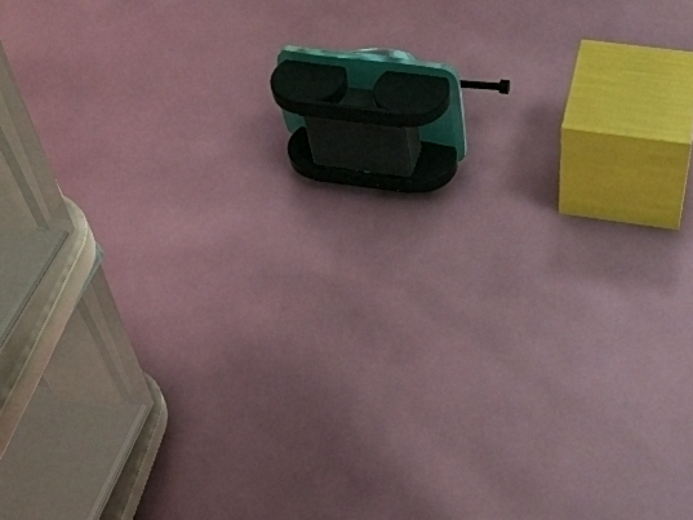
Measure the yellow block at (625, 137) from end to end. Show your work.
Actual size ≈ 4.7 cm
Edge pixels: (615, 220), (638, 46)
Size in the image = sqrt((638 - 615)^2 + (220 - 46)^2) = 176 px
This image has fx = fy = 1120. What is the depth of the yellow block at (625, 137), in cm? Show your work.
Distance = focal length * actual size / size in the image = 1120 * 4.7 / 176 = 29.9 cm
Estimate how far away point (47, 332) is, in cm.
19.8
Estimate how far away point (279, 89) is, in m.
0.291
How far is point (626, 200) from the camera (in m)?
0.293
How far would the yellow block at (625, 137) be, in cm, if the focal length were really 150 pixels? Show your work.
Distance = focal length * actual size / size in the image = 150 * 4.7 / 176 = 4.0 cm
